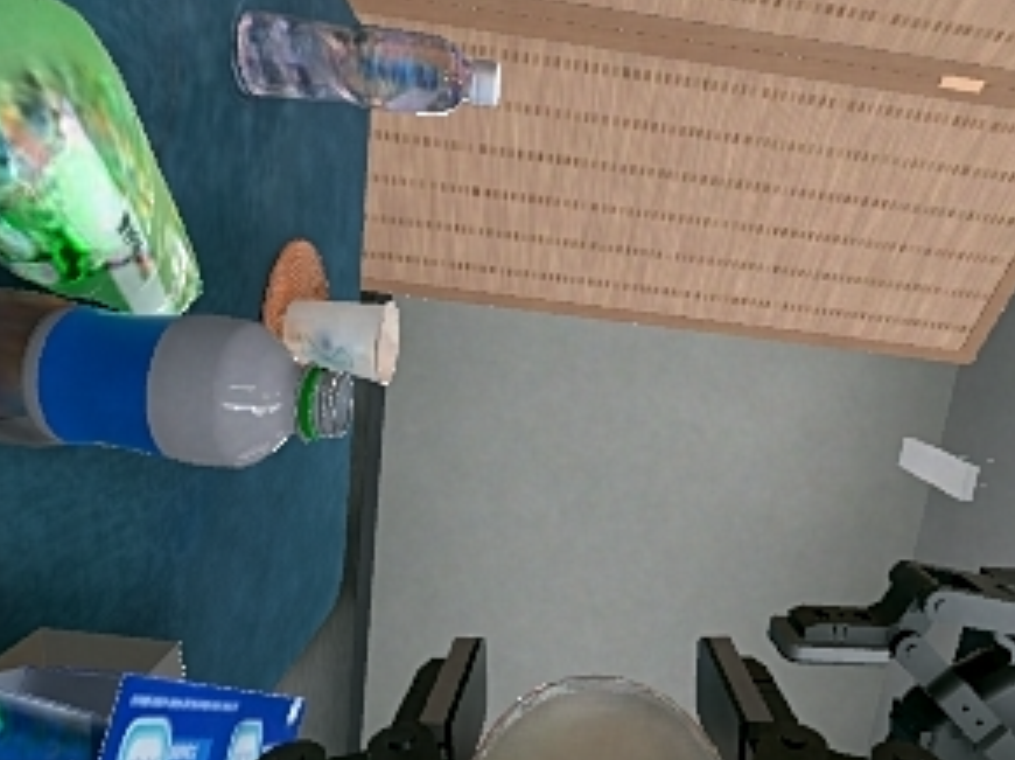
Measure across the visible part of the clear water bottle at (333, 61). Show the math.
Physical span: about 15.1 cm
Endpoints: (238, 49), (468, 79)
Span in pixels = sqrt((468 - 238)^2 + (79 - 49)^2) = 232 px
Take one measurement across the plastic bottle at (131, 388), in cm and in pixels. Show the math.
Physical span: about 5.1 cm
Endpoints: (125, 447), (140, 315)
Span in pixels = sqrt((140 - 125)^2 + (447 - 315)^2) = 133 px
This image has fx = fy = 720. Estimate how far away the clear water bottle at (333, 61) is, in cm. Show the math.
Distance from the camera = focal length * physical span / span in pixels = 720 * 15.1 / 232 = 46.9 cm
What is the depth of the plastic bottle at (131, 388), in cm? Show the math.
Distance from the camera = focal length * physical span / span in pixels = 720 * 5.1 / 133 = 27.6 cm
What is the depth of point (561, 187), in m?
1.111
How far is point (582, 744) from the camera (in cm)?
14.8
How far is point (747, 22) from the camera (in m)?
0.941
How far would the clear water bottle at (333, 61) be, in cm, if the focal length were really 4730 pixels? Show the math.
Distance from the camera = focal length * physical span / span in pixels = 4730 * 15.1 / 232 = 307.9 cm
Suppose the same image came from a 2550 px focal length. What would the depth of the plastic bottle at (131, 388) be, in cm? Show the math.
Distance from the camera = focal length * physical span / span in pixels = 2550 * 5.1 / 133 = 97.8 cm
